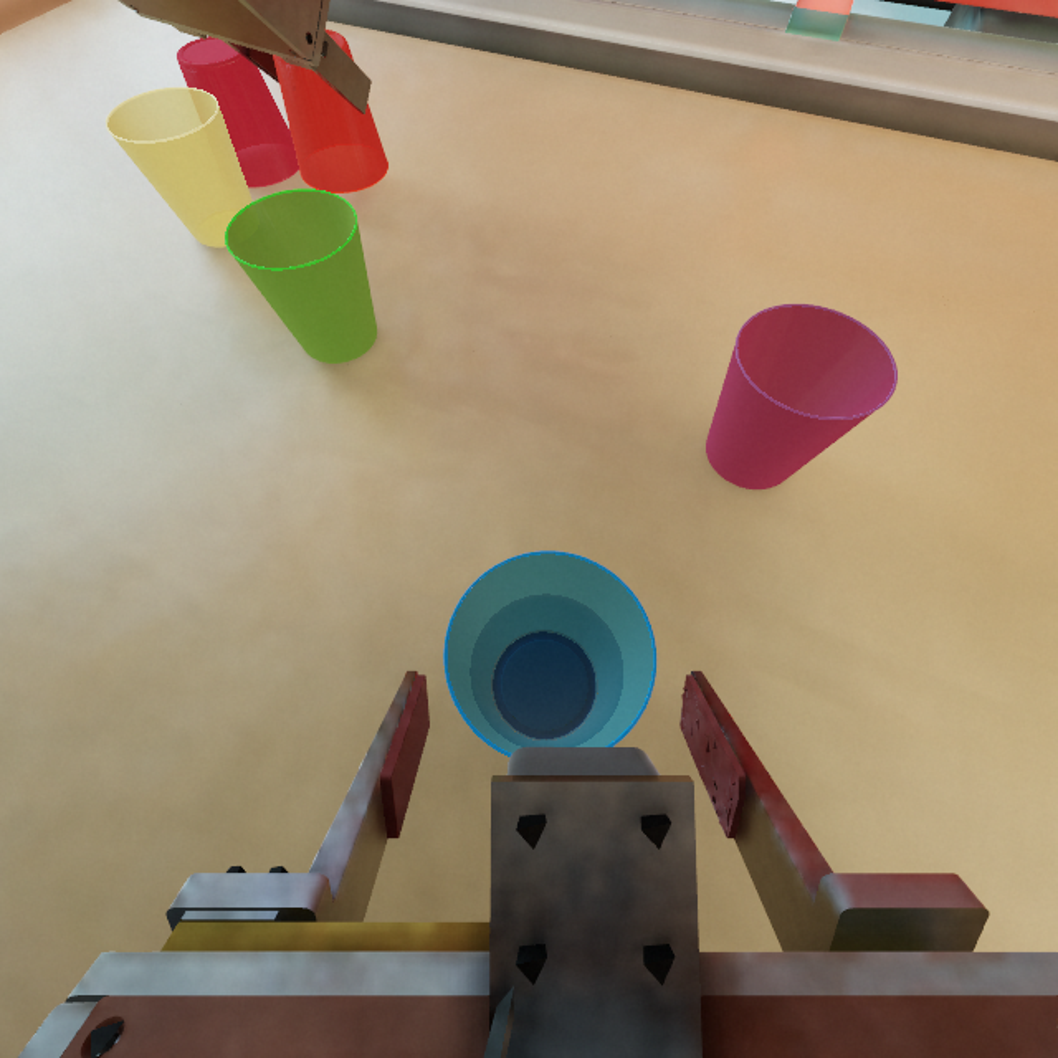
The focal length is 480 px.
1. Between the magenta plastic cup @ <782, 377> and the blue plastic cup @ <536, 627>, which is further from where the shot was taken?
The magenta plastic cup
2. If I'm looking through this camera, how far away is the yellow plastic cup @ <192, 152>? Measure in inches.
13.3 in
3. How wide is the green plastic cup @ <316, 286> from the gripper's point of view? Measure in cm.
6.9 cm
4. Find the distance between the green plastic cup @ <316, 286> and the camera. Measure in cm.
28.1 cm
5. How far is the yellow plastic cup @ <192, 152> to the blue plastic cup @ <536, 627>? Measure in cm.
41.0 cm
